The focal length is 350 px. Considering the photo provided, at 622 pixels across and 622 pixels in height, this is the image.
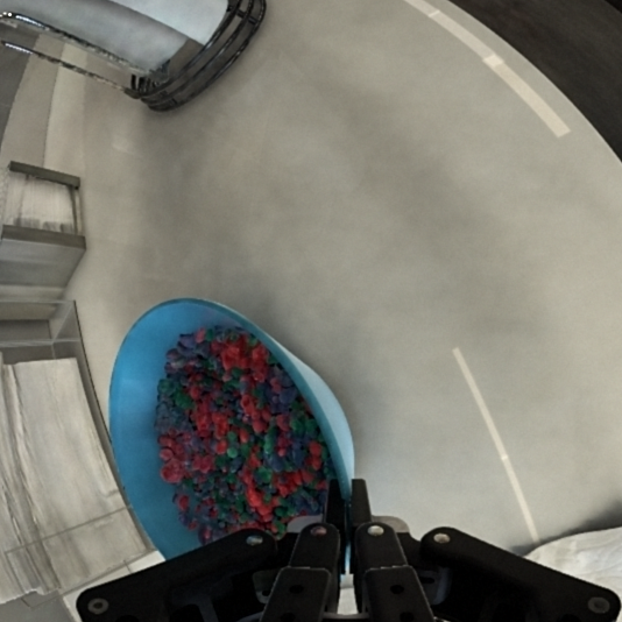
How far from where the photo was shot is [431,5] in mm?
179

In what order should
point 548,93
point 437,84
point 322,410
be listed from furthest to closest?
point 437,84 → point 548,93 → point 322,410

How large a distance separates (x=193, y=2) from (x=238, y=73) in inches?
3.14

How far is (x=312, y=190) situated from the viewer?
0.211 meters

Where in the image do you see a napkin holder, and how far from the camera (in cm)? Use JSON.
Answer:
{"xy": [43, 261], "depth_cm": 33.5}

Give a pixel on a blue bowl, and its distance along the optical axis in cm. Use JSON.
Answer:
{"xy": [139, 381], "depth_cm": 20.5}

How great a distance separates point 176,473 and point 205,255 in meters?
0.152

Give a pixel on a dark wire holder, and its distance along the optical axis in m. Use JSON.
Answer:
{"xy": [234, 12], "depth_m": 0.233}

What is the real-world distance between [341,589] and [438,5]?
0.412 metres

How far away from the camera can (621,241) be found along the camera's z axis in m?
0.123

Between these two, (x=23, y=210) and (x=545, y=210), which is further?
(x=23, y=210)

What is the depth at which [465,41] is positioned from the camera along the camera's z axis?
0.167m

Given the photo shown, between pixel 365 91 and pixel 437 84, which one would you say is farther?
pixel 365 91

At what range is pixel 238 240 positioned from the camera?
9.37 inches

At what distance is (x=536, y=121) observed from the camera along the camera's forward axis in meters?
0.147

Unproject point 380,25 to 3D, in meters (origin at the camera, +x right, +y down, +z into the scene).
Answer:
(0.043, -0.212, 0.197)

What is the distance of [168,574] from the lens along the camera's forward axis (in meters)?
0.064

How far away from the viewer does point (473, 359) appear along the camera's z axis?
15.8 cm

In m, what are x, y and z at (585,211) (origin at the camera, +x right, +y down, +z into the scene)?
(0.133, -0.056, 0.134)

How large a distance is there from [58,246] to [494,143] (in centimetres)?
42.2
